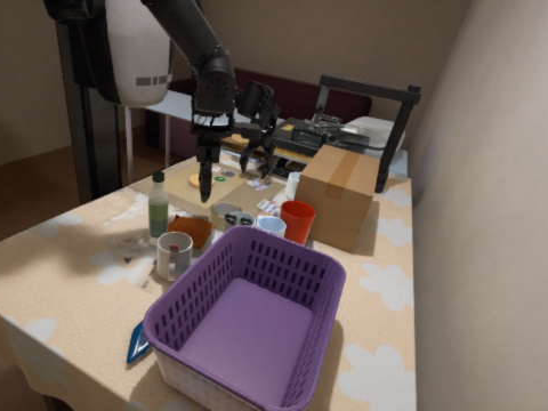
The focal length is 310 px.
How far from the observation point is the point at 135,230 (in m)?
0.824

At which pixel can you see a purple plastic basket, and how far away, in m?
(254, 308), 0.672 m

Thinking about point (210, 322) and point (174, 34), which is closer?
point (174, 34)

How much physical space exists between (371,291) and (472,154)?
2.259 ft

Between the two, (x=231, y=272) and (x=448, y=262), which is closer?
(x=231, y=272)

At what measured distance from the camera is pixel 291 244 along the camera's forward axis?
0.683 m

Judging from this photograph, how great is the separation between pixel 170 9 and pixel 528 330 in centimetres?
78.6

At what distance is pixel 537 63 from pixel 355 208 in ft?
2.010

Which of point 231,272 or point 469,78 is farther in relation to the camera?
point 469,78

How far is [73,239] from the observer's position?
2.434 ft

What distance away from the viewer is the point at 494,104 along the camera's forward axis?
112.4 cm

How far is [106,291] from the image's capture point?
0.628 m

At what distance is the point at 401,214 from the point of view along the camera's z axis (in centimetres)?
122.4

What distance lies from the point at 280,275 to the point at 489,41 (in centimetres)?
155.4

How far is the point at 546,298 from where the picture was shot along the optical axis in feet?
1.745

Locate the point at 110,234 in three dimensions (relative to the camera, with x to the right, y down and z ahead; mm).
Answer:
(-437, 78, 786)

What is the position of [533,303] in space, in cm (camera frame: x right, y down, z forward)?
(41.8, 15.9, 55.6)

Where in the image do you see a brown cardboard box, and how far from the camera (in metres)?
(335,184), 0.863 metres

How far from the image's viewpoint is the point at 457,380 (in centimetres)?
69.6

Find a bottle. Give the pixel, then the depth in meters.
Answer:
(160, 203), 0.722 meters

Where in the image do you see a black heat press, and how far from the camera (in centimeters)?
(300, 145), 126.5 centimeters
